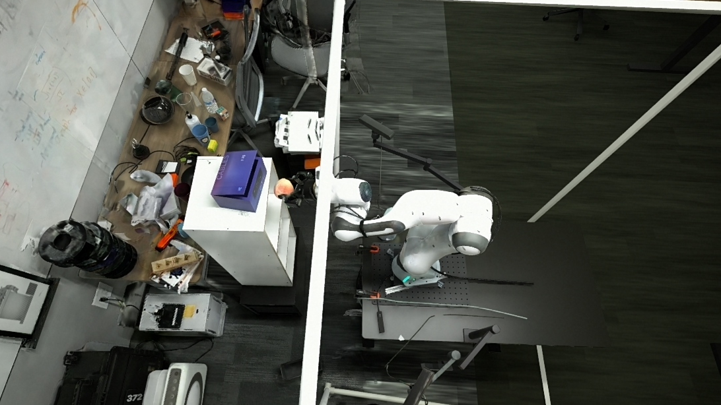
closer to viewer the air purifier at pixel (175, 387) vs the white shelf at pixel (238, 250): the white shelf
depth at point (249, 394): 2.32 metres
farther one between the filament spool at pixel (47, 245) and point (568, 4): the filament spool at pixel (47, 245)
